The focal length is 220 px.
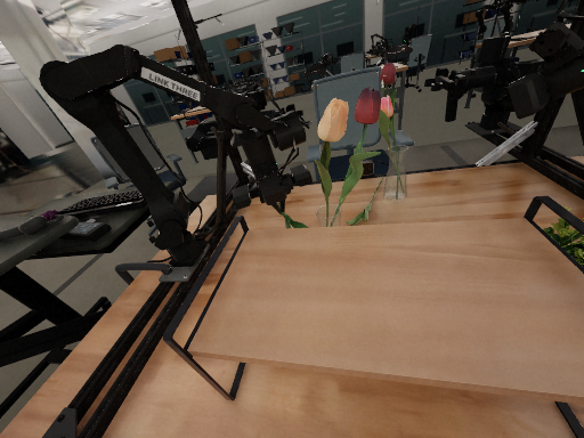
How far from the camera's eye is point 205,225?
0.673 meters

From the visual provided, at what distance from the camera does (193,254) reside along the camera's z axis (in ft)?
1.714

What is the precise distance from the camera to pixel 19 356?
0.690 meters

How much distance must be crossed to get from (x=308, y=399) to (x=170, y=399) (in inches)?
8.08

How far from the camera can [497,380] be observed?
16.4 centimetres

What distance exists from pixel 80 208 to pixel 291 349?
36.93 inches

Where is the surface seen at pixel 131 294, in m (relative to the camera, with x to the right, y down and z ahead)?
(-0.374, 0.177, 0.522)

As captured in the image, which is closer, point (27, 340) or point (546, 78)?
point (546, 78)

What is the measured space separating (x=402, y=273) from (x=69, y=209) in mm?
1064

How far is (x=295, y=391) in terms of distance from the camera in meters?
0.306

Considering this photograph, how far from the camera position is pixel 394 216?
55.7 cm

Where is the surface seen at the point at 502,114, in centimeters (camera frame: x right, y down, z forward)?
(70.6, -35.0, 75.1)

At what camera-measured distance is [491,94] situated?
2.390 ft

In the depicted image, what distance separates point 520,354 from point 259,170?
43.8 cm

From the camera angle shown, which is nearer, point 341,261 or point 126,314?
point 341,261

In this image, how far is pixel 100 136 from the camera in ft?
1.208

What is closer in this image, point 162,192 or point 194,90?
point 194,90
